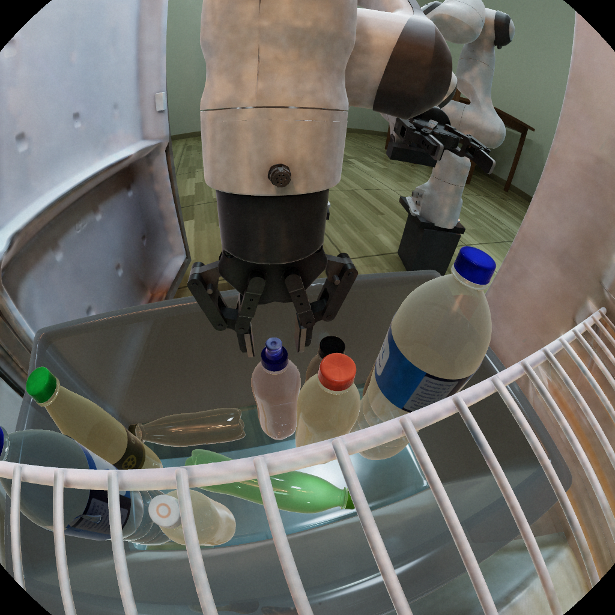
1. Nearer to camera: the white wire shelf located at <356, 442>, or the purple cap bottle located at <281, 402>? Format: JSON
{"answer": "white wire shelf"}
2. Is the clear bottle located at <215, 426> farther from the camera than pixel <449, 68>? Format: JSON
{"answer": true}
3. depth of pixel <137, 256>
Use centimeters. A rough figure will do. Format: JSON
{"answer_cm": 52}
4. Estimate the distance between the camera and pixel <62, 286>. Use centimeters. A rough figure will do. Format: JSON
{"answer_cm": 29}
5. Compute the depth of pixel <166, 236> in camera coordinates. Use centimeters. A rough figure will do. Format: JSON
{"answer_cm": 66}
6. I'd like to know the distance between pixel <62, 286> and the white wire shelf located at <356, 442>. Use centimeters. A rough figure will do. Format: JSON
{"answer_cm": 44}
7. Say the depth of pixel <549, 167>. Use centimeters. A rough figure will do. Format: JSON
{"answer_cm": 16}
8. Where along the depth axis is pixel <206, 206>, counting from the camera? Use centimeters. A rough figure will do. Format: JSON
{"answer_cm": 120}
